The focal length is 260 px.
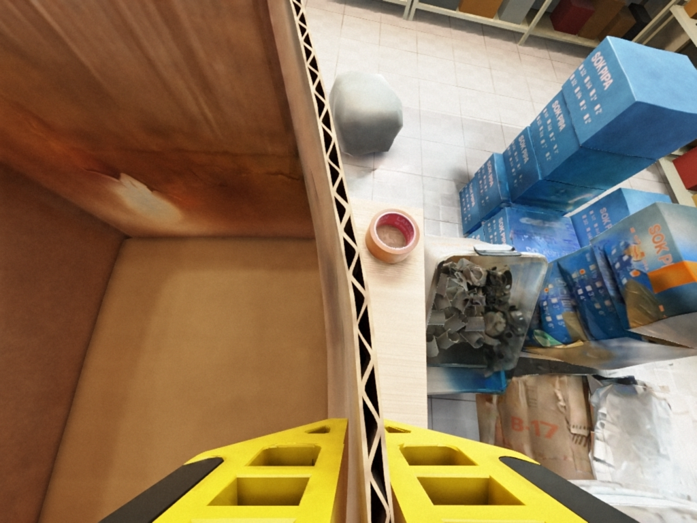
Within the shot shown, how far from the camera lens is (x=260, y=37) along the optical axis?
0.15 m

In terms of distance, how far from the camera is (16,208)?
268 millimetres

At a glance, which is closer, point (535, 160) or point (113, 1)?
point (113, 1)

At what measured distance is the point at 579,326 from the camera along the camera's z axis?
78.0cm

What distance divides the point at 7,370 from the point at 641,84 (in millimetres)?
1421

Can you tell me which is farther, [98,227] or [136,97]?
[98,227]

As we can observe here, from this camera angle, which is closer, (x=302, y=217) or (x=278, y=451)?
(x=278, y=451)

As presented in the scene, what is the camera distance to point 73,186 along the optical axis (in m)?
0.28

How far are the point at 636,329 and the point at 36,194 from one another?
1.12m

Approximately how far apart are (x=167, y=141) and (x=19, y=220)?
0.20m

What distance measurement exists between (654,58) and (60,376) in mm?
1591

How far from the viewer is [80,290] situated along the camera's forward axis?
1.092 ft

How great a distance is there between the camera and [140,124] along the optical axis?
8.21 inches

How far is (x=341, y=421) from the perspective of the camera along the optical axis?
0.215ft

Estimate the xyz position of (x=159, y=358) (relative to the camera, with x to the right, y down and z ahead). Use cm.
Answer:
(-24.3, 12.5, 33.9)

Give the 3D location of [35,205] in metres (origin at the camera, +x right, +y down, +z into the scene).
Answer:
(-0.338, -0.060, 0.284)

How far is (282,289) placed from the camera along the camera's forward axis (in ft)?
1.23
